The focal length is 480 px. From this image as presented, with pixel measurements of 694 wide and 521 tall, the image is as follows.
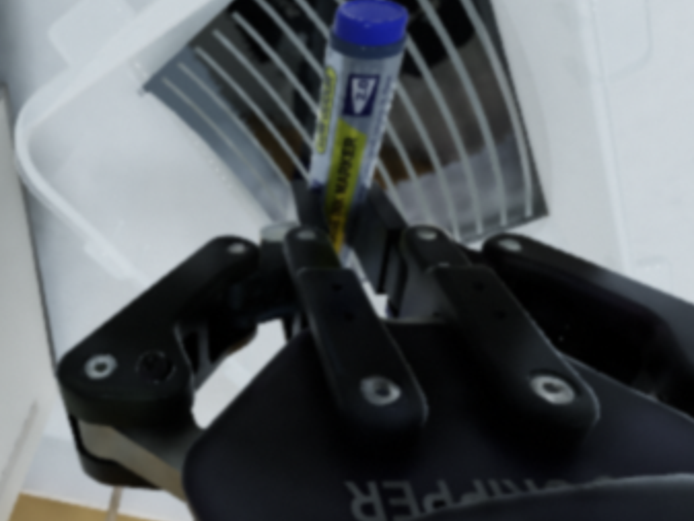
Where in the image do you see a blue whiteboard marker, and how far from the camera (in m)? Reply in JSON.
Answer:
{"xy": [361, 44], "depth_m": 0.116}

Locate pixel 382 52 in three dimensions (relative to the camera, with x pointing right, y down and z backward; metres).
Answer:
(0.003, -0.047, -0.117)

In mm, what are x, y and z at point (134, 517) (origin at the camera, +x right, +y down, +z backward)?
(-204, 238, -395)

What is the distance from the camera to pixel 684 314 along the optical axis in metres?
0.11

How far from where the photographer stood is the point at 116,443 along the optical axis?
74mm

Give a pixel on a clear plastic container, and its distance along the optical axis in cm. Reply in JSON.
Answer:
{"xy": [120, 130], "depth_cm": 14.3}

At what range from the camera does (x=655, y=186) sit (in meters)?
0.22

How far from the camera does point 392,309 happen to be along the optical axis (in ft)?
0.45

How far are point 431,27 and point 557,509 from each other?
151 mm

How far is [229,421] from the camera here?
0.07 metres

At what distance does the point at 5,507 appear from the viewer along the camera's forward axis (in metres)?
0.23

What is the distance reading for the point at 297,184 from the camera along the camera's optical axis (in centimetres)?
15.6

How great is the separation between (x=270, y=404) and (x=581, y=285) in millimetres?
74

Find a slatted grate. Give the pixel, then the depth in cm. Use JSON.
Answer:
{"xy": [478, 157], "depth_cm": 19.9}

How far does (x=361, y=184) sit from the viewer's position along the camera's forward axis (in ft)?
0.48
